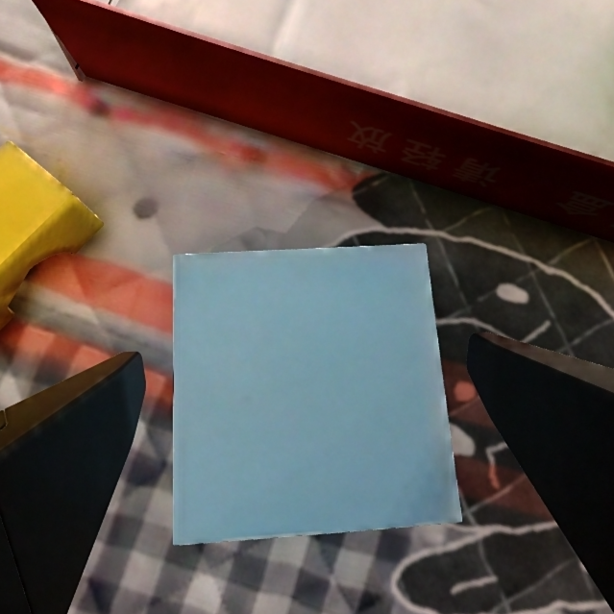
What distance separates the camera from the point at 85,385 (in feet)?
0.267

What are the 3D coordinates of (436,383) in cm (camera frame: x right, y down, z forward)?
(2.8, 1.7, 9.8)

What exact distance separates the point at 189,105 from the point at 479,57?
119 millimetres

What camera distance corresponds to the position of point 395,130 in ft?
0.468

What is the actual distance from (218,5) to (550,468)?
19.5 cm

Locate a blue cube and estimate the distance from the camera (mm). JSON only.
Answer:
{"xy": [272, 355], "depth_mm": 96}

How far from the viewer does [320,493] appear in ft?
0.303

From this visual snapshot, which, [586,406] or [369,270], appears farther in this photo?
[369,270]

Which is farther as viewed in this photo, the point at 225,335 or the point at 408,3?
the point at 408,3

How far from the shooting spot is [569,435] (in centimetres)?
8.1

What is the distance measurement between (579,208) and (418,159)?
5.8 cm

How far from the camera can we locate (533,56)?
179 mm

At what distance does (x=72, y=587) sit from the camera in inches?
2.94

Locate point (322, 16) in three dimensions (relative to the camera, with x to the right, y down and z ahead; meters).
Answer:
(0.006, -0.119, 0.176)

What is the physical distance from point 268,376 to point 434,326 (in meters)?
0.039

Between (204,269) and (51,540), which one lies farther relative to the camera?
(204,269)

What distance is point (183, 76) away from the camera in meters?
0.150

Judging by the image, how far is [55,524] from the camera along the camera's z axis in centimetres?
7.0
